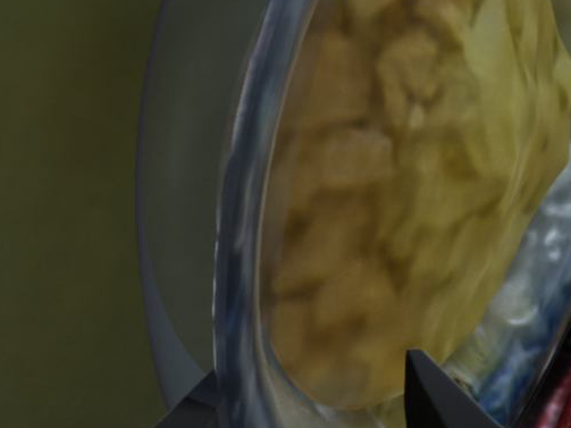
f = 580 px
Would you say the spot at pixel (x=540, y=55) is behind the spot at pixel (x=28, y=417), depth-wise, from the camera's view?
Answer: Yes
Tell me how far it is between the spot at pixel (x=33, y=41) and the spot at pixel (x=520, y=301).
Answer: Approximately 7.6 inches
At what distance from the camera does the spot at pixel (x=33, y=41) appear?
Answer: Approximately 4.6 inches
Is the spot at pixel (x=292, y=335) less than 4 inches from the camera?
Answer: No
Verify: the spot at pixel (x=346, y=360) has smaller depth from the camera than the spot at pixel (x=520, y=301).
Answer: Yes
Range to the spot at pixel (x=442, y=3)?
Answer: Approximately 5.5 inches
